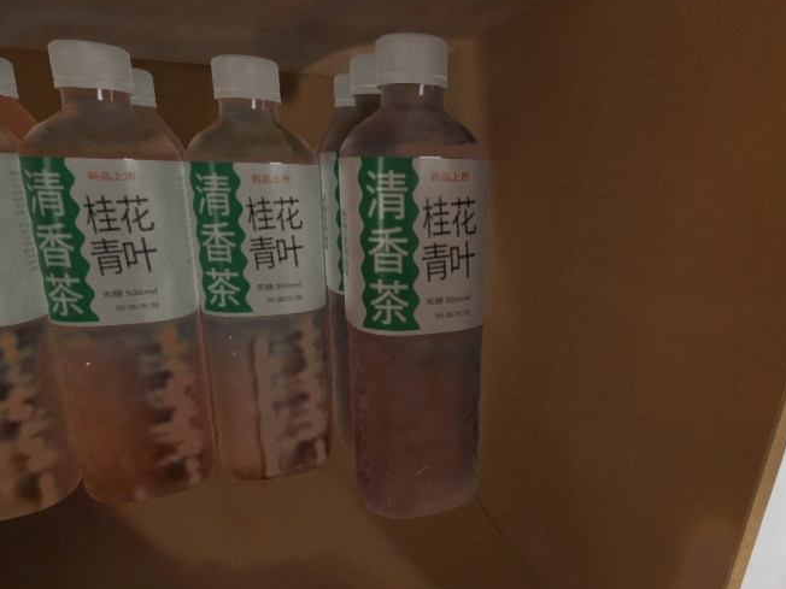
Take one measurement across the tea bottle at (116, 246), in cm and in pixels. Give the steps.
Actual size ~ 18.3 cm
Edge pixels: (84, 87), (167, 495)
Size in pixels = sqrt((167 - 84)**2 + (495 - 87)**2) = 416 px
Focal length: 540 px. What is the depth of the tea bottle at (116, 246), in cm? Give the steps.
Distance = focal length * actual size / size in pixels = 540 * 18.3 / 416 = 23.8 cm
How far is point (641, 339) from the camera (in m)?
0.142
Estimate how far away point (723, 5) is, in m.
0.108
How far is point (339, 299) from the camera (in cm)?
27.3
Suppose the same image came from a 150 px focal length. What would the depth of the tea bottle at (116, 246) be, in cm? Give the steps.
Distance = focal length * actual size / size in pixels = 150 * 18.3 / 416 = 6.6 cm
